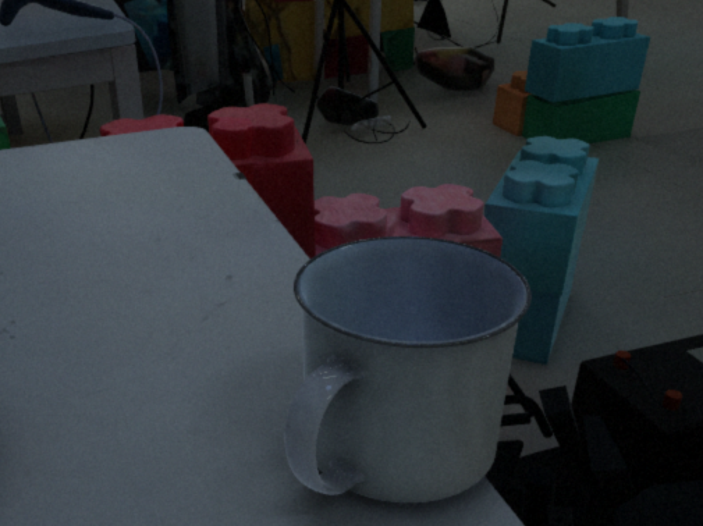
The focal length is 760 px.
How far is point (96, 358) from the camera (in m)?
0.497
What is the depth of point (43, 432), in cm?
43.6
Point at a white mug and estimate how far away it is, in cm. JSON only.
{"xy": [373, 429], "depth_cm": 35.2}
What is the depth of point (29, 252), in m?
0.636
